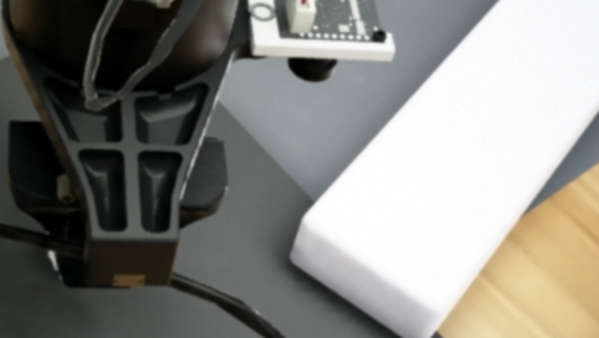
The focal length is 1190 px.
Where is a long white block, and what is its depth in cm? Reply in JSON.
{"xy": [519, 108], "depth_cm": 43.5}
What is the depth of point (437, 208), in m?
0.401
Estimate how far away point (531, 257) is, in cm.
43.4
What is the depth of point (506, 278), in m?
0.427
